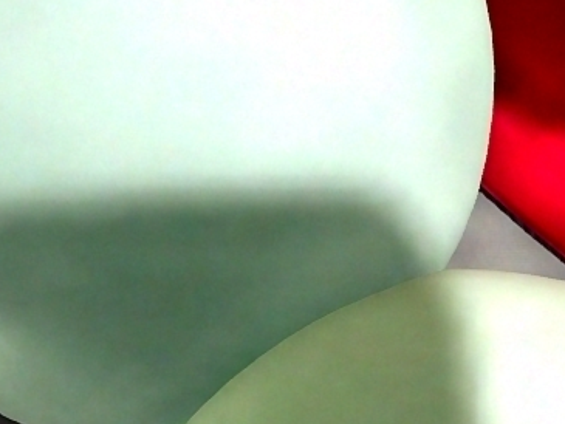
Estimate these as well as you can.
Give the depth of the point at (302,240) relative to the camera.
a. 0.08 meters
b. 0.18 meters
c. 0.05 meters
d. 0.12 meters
d. 0.12 meters

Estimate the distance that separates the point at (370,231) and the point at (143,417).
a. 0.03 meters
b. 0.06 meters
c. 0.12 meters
a. 0.03 meters

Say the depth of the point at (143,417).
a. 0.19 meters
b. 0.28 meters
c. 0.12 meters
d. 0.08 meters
c. 0.12 meters

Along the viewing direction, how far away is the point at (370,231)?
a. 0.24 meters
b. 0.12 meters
b. 0.12 meters

